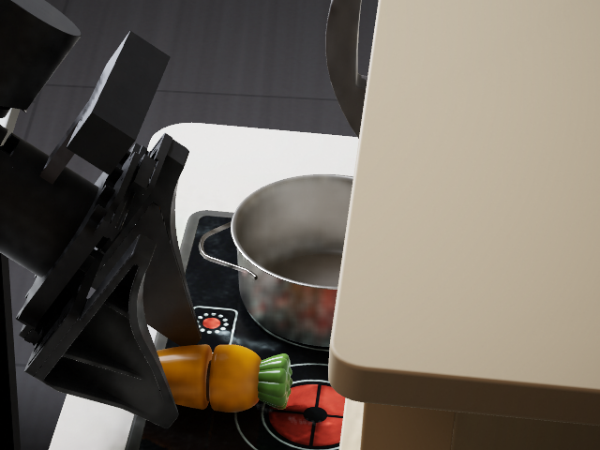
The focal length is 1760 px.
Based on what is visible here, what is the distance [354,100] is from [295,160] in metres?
0.520

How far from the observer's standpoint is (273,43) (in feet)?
8.281

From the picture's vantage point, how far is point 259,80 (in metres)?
2.436

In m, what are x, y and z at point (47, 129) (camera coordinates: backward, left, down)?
(-2.306, 0.331, -0.125)

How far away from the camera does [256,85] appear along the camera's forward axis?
7.950 feet

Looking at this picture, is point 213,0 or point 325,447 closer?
point 325,447

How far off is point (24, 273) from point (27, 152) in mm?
1150

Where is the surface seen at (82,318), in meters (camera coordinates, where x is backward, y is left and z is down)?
(-0.890, 0.110, 0.047)

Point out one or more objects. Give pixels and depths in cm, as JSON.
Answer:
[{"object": "orange carrot", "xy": [232, 380], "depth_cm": 97.4}]

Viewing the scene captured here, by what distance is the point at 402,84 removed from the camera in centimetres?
51.2

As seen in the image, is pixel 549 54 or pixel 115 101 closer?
pixel 549 54

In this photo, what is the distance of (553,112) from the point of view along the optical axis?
503mm

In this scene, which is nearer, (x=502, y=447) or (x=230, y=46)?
(x=502, y=447)

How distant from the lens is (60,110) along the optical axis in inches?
92.45

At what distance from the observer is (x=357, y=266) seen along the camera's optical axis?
1.433 ft

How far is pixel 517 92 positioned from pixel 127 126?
371mm

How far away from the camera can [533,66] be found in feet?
1.721

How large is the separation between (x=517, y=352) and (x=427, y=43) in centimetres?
14.9
